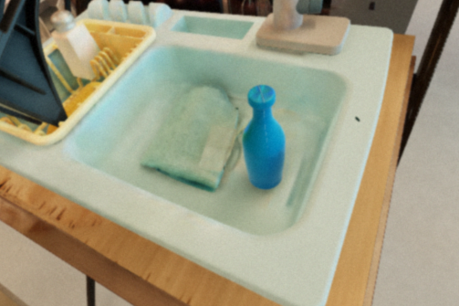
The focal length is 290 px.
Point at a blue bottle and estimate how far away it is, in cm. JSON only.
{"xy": [263, 161], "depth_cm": 21.6}
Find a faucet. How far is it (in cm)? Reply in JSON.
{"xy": [329, 39], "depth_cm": 25.8}
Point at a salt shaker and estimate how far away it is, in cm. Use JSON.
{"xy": [71, 42], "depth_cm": 32.3}
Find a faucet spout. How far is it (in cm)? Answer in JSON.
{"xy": [287, 5], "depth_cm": 25.8}
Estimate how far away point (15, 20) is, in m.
0.214
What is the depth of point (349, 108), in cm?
21.9
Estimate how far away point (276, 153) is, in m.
0.211
